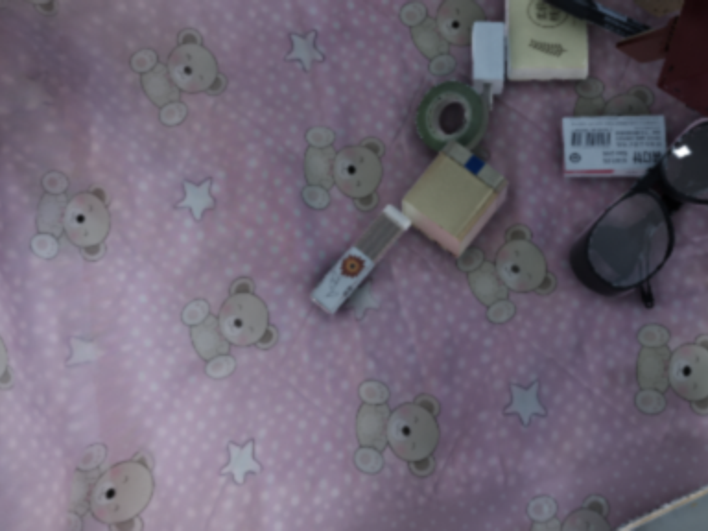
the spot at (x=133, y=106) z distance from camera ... 1020 mm
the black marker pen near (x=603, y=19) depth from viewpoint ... 988 mm
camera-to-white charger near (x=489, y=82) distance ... 990 mm
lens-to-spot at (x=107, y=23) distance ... 1038 mm
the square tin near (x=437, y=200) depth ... 946 mm
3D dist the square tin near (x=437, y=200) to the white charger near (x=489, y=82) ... 99 mm
